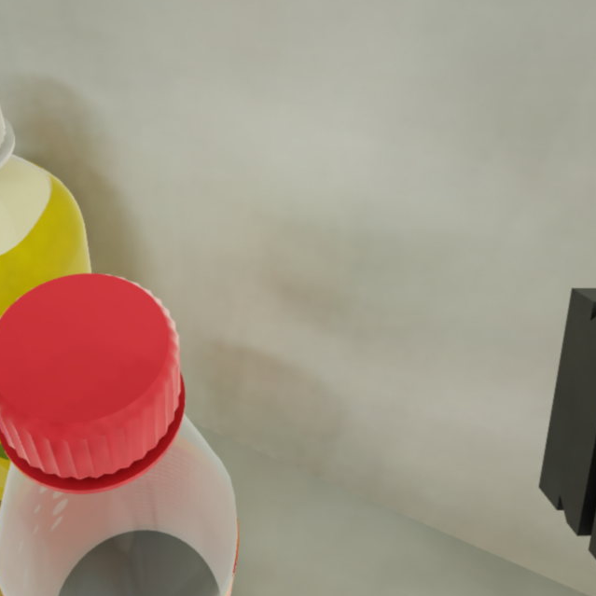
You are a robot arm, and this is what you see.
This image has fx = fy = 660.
Seen from the camera, which is farther off, pixel x=64, y=47 or pixel x=394, y=409? Pixel x=394, y=409
Tell me the distance from the viewpoint to pixel x=498, y=29. ~144 mm
depth from camera for pixel x=91, y=50 ~185 mm
Between pixel x=59, y=473 and pixel x=429, y=478, which is at greater depth? Pixel x=429, y=478
